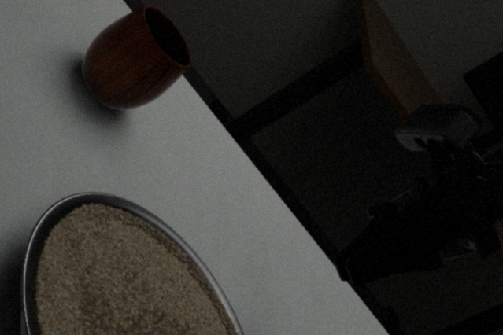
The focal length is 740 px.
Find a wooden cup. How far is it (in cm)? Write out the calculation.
Position in the image: (131, 79)
Endpoints: (92, 92), (177, 28)
Span in pixels = sqrt((177 - 92)**2 + (92 - 28)**2) = 106 px
Physical span ~ 9.8 cm
Distance from the camera = focal length * physical span / span in pixels = 740 * 9.8 / 106 = 68.4 cm
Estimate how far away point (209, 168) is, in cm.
79.6
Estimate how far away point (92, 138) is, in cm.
63.0
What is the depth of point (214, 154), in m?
0.823
